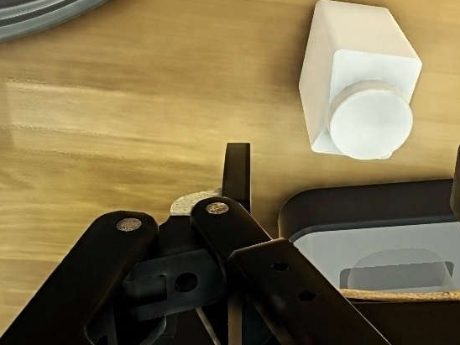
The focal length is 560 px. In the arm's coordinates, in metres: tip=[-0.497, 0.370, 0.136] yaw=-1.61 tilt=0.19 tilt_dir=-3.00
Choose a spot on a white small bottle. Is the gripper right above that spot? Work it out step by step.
White small bottle: at (362, 49)
Going straight down, the gripper lands at: (329, 97)
Offset right in the image ≈ 0.011 m
Offset up in the image ≈ 0.016 m
Image right, in the arm's axes = (cos(yaw), sin(yaw)) = (cos(-1.61), sin(-1.61)) = (-0.039, -0.999)
Image up, in the arm's axes = (-sin(yaw), cos(yaw)) = (0.999, -0.039)
Move = offset right × image right + offset up × image up = 0.011 × (-0.039, -0.999) + 0.016 × (0.999, -0.039) = (0.016, -0.012) m
Target = tip + move = (-0.497, 0.370) + (0.016, -0.012) = (-0.481, 0.358) m
Length of the move = √(0.016² + (-0.012)²) = 0.02000 m
Lined up (within 0.02 m)? 0.02000 ≥ 0.02, so no
